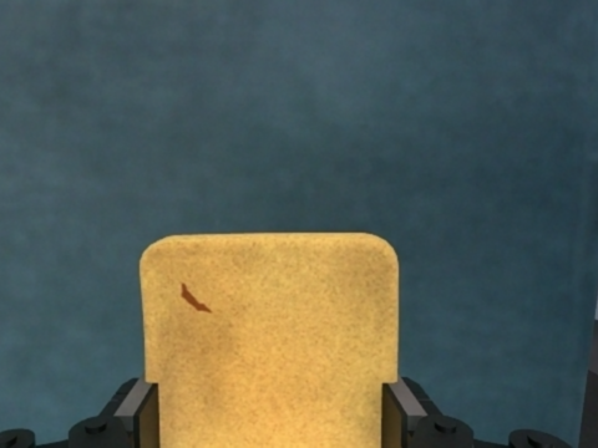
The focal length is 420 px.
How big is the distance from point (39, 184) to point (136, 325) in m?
0.096

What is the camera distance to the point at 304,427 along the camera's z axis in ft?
0.416

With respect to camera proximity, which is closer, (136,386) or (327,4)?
(136,386)

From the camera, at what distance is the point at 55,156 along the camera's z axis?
0.225 m

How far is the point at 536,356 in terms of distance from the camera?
25.2cm

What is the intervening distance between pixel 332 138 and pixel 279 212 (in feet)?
0.162

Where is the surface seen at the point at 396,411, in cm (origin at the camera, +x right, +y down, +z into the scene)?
(2.5, 4.9, 11.3)

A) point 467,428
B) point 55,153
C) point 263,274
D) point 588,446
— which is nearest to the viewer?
point 467,428

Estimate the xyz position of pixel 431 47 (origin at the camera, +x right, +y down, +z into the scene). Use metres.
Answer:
(0.071, -0.095, 0.235)

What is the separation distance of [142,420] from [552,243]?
232mm

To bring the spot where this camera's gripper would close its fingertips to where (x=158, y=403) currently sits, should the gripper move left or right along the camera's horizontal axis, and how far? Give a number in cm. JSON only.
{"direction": "left", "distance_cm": 3.1}

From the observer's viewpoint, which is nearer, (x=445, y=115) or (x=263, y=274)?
(x=263, y=274)

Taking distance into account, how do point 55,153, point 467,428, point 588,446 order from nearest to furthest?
point 467,428, point 55,153, point 588,446

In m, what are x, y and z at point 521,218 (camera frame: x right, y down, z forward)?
(0.121, -0.003, 0.245)

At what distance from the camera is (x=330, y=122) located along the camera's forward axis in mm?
234

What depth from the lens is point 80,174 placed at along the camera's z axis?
227 millimetres

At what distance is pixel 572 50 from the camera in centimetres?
24.0

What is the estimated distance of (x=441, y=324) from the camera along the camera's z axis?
24.7 centimetres

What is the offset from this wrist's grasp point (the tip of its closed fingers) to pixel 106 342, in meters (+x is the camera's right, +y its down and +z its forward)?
(-0.100, 0.012, 0.091)

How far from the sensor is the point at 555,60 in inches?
9.45

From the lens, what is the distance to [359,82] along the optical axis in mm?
234

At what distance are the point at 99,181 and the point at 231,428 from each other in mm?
162

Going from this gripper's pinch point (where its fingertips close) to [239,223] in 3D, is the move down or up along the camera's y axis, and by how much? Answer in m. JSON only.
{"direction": "up", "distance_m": 0.057}

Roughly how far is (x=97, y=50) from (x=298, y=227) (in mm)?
146

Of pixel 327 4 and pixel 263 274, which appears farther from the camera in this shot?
pixel 327 4

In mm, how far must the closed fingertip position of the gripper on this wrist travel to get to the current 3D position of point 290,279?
46
